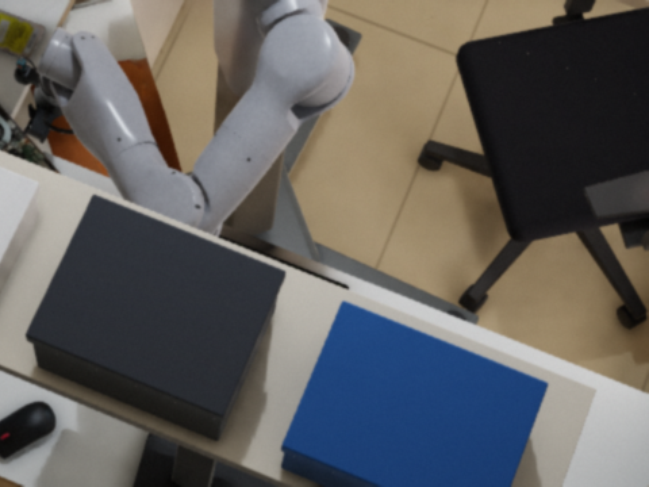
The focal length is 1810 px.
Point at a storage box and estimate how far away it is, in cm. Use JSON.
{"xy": [104, 307], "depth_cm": 209.8}
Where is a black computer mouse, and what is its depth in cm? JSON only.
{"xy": [37, 418], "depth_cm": 283.8}
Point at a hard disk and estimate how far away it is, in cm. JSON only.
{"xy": [6, 33], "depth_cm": 310.6}
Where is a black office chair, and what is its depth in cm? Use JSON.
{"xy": [559, 153], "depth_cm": 336.8}
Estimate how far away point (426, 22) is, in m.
4.018
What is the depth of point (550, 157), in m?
3.365
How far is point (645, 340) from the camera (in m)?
3.765
